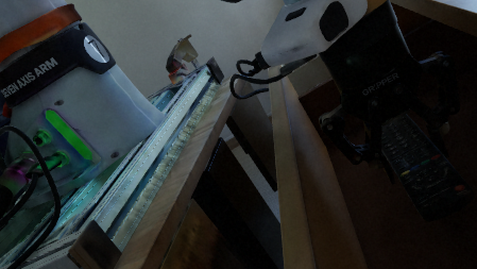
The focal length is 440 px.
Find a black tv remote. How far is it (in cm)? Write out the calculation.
Position in the image: (442, 182)
Opposite edges: (400, 182), (442, 154)
Span in the image = sqrt((442 - 400)^2 + (182 - 154)^2) = 50 px
True span ≈ 5.0 cm
Depth = focal length * true span / span in the image = 440 * 5.0 / 50 = 44.0 cm
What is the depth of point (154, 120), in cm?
55.0
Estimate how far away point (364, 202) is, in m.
0.608
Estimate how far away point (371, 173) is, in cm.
65.8
